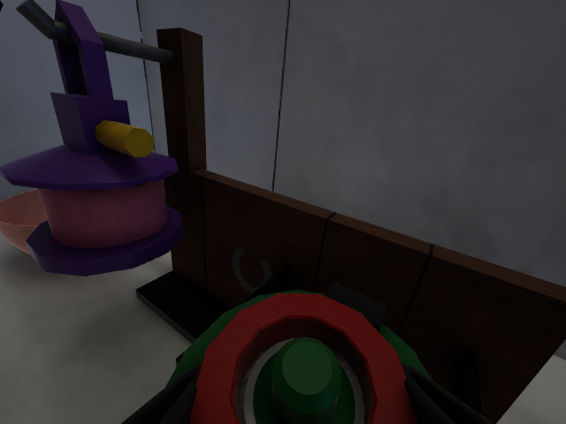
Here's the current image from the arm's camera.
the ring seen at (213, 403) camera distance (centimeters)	6.6
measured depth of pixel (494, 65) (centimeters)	22.6
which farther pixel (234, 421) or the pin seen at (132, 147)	pin seen at (132, 147)
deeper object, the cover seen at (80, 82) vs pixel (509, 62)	pixel (509, 62)
